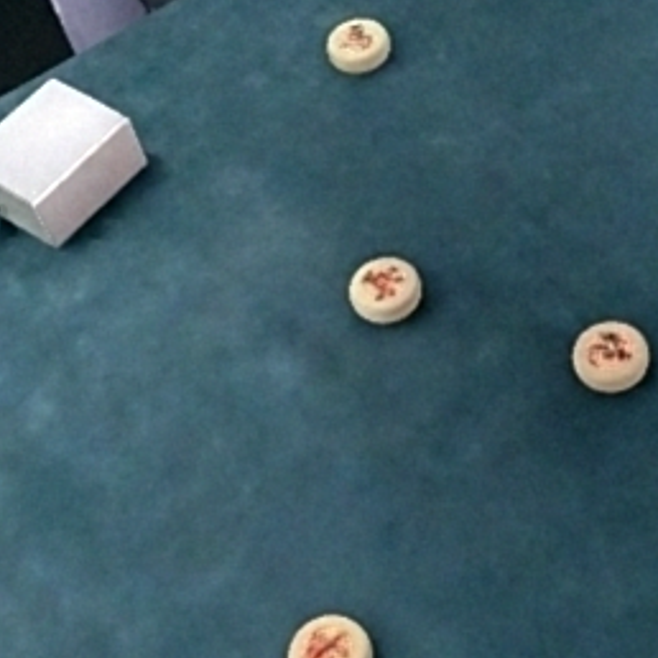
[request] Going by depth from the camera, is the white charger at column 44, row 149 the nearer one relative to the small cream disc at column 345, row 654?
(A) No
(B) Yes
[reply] A
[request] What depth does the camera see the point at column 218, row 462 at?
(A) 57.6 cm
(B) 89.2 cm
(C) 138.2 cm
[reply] A
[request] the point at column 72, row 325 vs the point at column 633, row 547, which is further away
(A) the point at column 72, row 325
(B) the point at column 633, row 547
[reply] A
